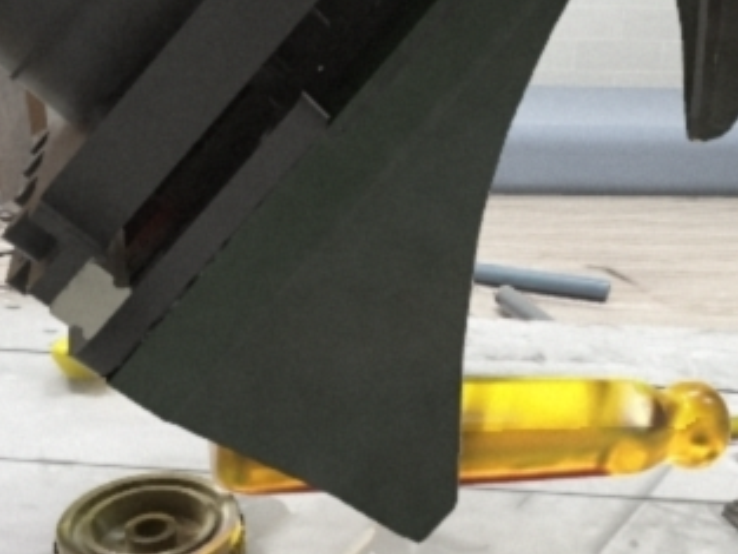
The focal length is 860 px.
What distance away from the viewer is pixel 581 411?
0.186 m

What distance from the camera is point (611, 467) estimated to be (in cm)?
19.0

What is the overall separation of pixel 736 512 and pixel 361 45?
9.23 inches

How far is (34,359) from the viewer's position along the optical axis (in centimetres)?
40.7

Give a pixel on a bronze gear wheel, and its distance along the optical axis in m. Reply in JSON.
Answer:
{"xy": [196, 552], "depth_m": 0.241}

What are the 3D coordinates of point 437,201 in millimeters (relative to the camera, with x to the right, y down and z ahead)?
(11, -11, 135)

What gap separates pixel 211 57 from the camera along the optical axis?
0.375 feet

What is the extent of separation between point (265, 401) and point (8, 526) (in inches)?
7.34

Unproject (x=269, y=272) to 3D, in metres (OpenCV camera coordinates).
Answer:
(-0.014, 0.000, 0.124)

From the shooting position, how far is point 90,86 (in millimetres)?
127

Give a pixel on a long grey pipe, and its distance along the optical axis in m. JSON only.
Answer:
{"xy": [552, 279], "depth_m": 1.438}

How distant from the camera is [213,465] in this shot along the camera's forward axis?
0.170 meters

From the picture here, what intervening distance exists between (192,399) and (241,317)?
0.015 metres

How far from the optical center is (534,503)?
298 millimetres

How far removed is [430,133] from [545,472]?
0.296 feet

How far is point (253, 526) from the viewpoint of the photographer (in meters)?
0.281

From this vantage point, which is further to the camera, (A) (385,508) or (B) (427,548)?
(B) (427,548)
